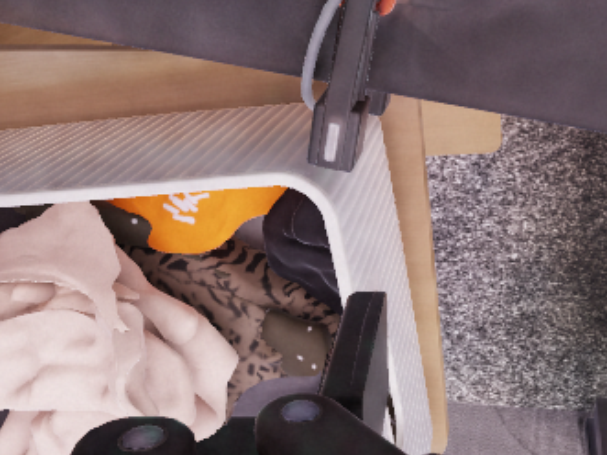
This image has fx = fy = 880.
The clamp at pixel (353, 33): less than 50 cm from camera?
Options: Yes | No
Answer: Yes
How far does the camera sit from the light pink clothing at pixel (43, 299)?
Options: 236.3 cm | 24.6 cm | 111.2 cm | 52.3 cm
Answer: 52.3 cm
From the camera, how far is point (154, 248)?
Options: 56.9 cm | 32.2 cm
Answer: 56.9 cm
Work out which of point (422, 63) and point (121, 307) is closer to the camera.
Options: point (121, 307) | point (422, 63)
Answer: point (422, 63)
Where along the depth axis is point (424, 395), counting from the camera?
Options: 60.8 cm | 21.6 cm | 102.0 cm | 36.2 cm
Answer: 60.8 cm
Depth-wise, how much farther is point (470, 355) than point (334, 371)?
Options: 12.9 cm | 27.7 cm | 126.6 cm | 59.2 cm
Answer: 126.6 cm
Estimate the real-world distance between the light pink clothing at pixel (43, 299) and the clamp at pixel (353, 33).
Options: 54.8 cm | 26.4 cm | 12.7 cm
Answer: 26.4 cm
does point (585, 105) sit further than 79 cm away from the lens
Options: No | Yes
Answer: No
